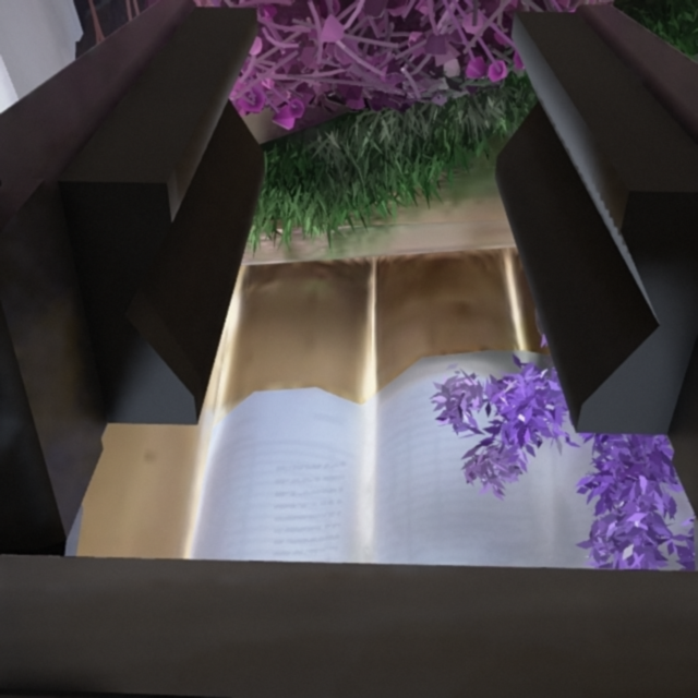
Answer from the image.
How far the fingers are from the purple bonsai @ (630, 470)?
15 cm
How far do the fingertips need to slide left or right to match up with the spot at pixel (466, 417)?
3 cm to the right
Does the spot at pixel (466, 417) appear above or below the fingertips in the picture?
below
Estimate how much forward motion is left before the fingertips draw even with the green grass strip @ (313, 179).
23 cm
